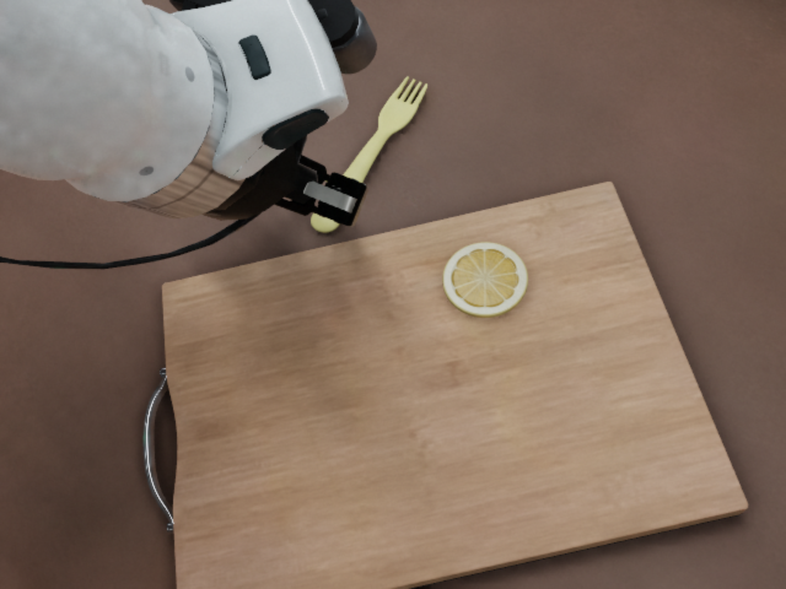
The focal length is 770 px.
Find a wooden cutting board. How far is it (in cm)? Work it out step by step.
Pixel: (366, 363)
Edges: (387, 232), (466, 576)
Size in pixels = sqrt((466 - 387)**2 + (576 - 232)**2) = 353 px
Actual size ~ 23.8 cm
Distance = focal length * actual size / size in pixels = 770 * 23.8 / 353 = 51.9 cm
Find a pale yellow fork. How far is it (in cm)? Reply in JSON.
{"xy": [389, 117], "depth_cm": 61.9}
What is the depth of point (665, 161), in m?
0.573
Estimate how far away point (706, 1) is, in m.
0.644
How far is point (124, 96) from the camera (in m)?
0.277
